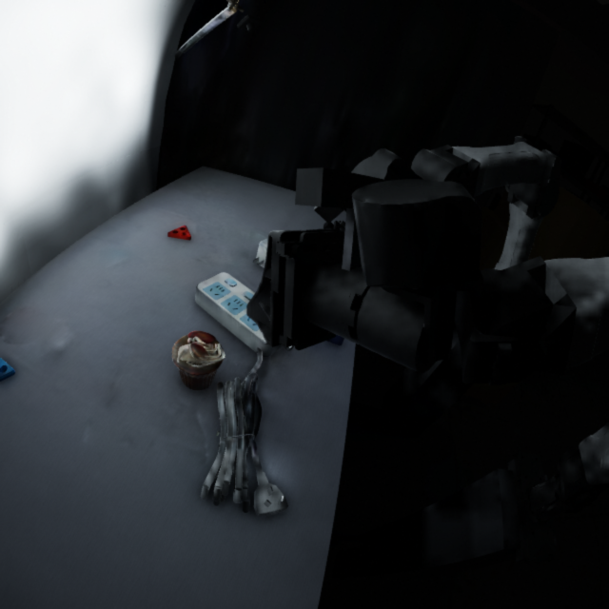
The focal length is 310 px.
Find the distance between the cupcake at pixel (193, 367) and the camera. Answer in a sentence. The cupcake at pixel (193, 367) sits about 345mm away.
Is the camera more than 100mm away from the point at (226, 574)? yep
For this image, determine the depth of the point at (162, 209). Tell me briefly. Maybe 700mm.
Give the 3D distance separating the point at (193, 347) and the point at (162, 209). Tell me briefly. Around 505mm, point to point.
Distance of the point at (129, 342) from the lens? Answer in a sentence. That's 402mm.
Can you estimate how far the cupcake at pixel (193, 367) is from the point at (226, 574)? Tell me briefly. Just about 235mm.
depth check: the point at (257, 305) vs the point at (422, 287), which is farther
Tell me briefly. The point at (257, 305), by depth.
